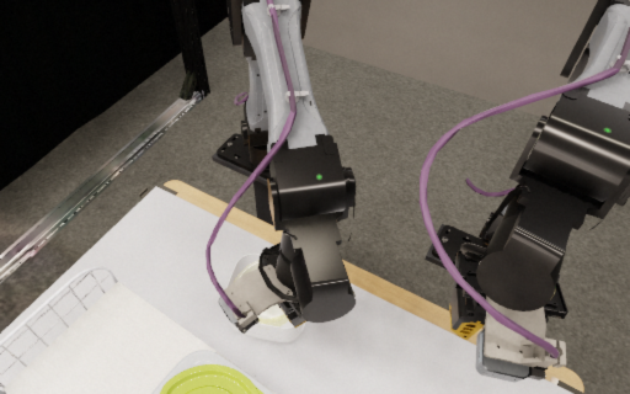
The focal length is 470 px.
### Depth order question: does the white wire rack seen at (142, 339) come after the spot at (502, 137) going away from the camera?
No.

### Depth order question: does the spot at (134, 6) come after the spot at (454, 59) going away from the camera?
No.

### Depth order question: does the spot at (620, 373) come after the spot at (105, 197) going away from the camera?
No.

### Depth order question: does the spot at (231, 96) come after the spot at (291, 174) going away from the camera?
Yes.

